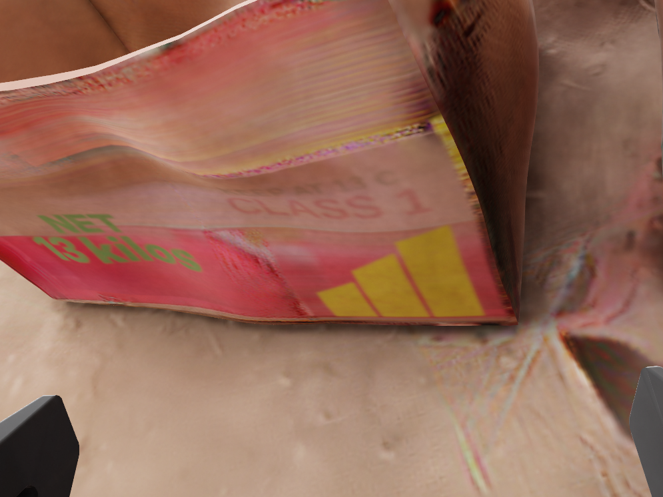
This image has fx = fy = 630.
Distance (pixel 462,171, pixel 233,197) (cm): 13.4
Distance (pixel 329,202, pixel 378,12) (cm): 11.6
Distance (pixel 232,91, pixel 82,111) (cm): 8.4
pixel 233,197 camera depth (cm): 35.6
